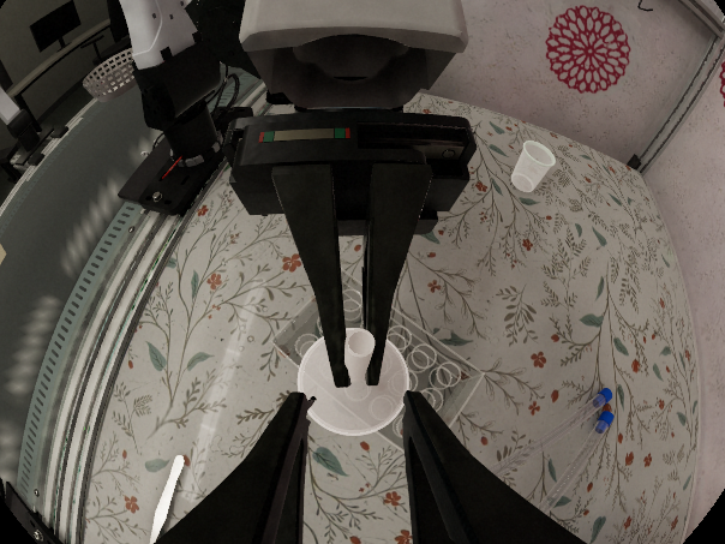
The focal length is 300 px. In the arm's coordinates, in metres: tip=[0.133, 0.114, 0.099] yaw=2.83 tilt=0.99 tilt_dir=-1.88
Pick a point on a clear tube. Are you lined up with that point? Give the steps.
Clear tube: at (589, 449)
Spot straight below the gripper: (353, 406)
Error right in the picture: about 0.211 m
Error up in the picture: about -0.070 m
Picture right, in the arm's axes = (cos(yaw), sin(yaw)) = (cos(2.83), sin(2.83)) = (-0.952, 0.307)
Picture up, in the arm's axes = (-sin(yaw), cos(yaw)) = (-0.307, -0.952)
Move = error right * picture right + error up * picture up = 0.211 * (-0.952, 0.307) + (-0.070) * (-0.307, -0.952) = (-0.179, 0.131) m
Goal = tip + move = (0.133, 0.114) + (-0.179, 0.131) = (-0.046, 0.245) m
Length of the move = sqrt((-0.179)^2 + 0.131^2) = 0.222 m
Lined up (within 0.02 m)? 0.222 >= 0.02, so no
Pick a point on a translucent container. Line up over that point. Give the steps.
Translucent container: at (534, 161)
Spot straight below the gripper: (353, 406)
Error right in the picture: about 0.206 m
Error up in the picture: about 0.231 m
Picture right, in the arm's axes = (cos(yaw), sin(yaw)) = (cos(2.83), sin(2.83)) = (-0.952, 0.307)
Picture up, in the arm's axes = (-sin(yaw), cos(yaw)) = (-0.307, -0.952)
Move = error right * picture right + error up * picture up = 0.206 * (-0.952, 0.307) + 0.231 * (-0.307, -0.952) = (-0.267, -0.157) m
Goal = tip + move = (0.133, 0.114) + (-0.267, -0.157) = (-0.134, -0.043) m
Length of the move = sqrt((-0.267)^2 + (-0.157)^2) = 0.310 m
Lined up before the move (within 0.02 m)? 0.310 >= 0.02, so no
